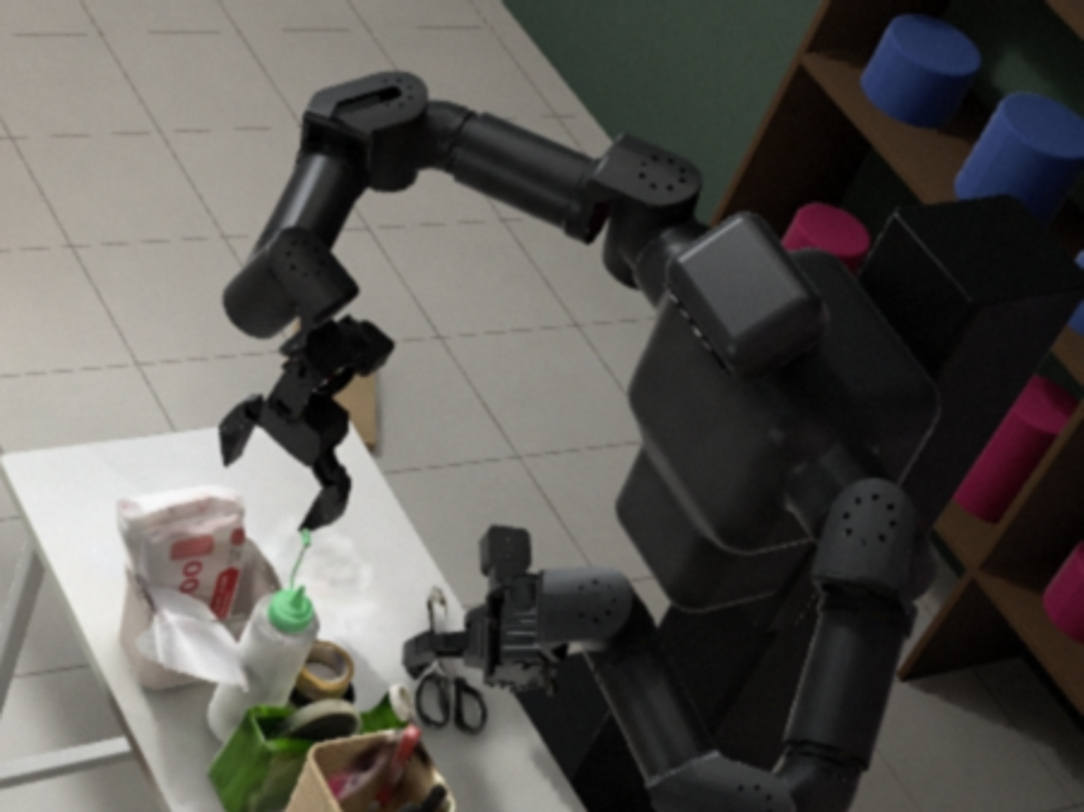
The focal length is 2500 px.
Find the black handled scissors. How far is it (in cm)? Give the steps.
Location: (479, 697)
Opposite edges: (425, 677), (478, 734)
Span in pixels = √((478 − 425)² + (734 − 677)²) = 78 px
Physical span ≈ 9.2 cm
Distance from the camera = focal length × physical span ÷ span in pixels = 2500 × 9.2 ÷ 78 = 294.9 cm
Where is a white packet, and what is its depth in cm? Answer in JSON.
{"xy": [205, 654], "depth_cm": 254.9}
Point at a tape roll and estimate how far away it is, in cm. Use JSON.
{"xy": [328, 719], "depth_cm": 257.5}
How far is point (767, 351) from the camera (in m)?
2.409
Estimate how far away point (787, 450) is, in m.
2.464
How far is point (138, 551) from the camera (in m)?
2.584
